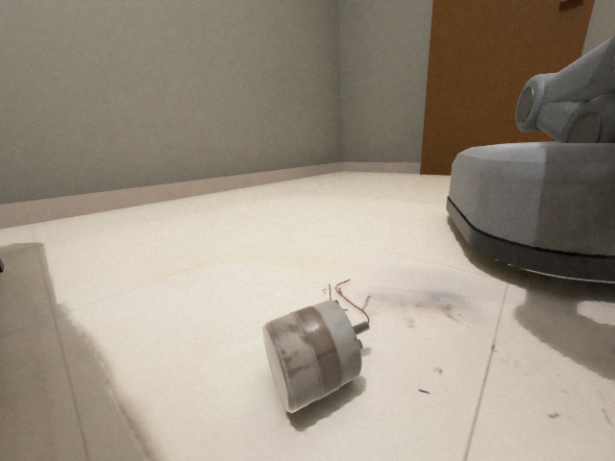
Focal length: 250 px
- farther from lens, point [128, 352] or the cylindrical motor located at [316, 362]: Point [128, 352]
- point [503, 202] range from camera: 434 millimeters
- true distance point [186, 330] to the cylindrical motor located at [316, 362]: 277 millimeters
